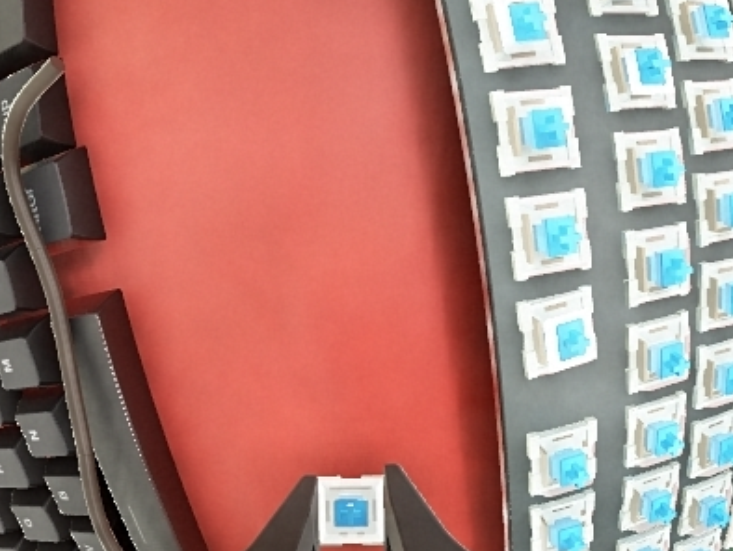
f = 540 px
Operator: With 0.01 meters more along my pointing direction, would I still be short of the menu keycap at (6,49)? Yes or no?
Robot: yes
Operator: The menu keycap at (6,49), left or right of the fingertips, and how much? I need it in m.
Robot: 0.077 meters to the left, more or less.
